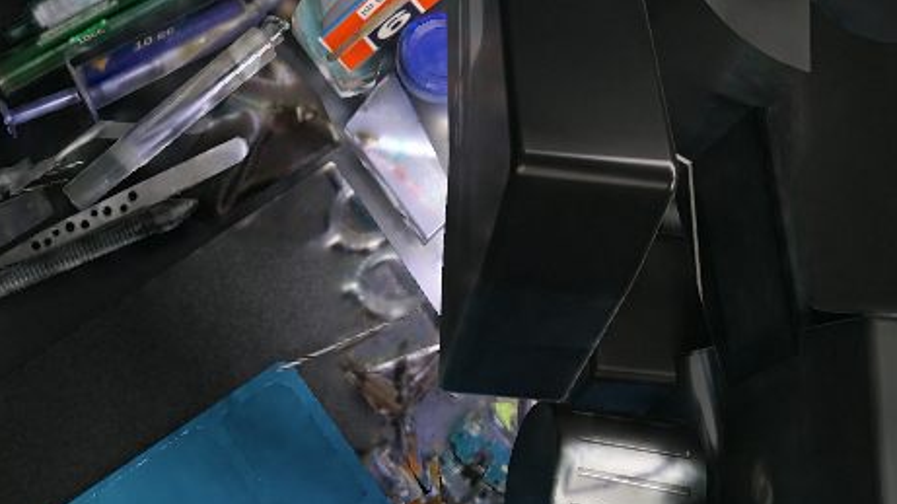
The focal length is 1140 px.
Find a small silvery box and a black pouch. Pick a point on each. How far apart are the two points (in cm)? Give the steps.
Small silvery box: pixel (388, 123), depth ≈ 48.5 cm
Black pouch: pixel (294, 117), depth ≈ 49.6 cm
Offset in the image plane ≈ 4.0 cm
Depth offset = 49.6 − 48.5 = 1.1 cm
Distance = √(offset in the image plane² + depth offset²) = √(4.0² + 1.1²) = 4.1 cm
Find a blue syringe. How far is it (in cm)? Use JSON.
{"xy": [137, 53], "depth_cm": 48.2}
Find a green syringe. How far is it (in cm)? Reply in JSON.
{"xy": [51, 4], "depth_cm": 49.0}
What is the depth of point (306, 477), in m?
0.454
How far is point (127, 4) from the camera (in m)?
0.491
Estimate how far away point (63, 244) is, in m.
0.480
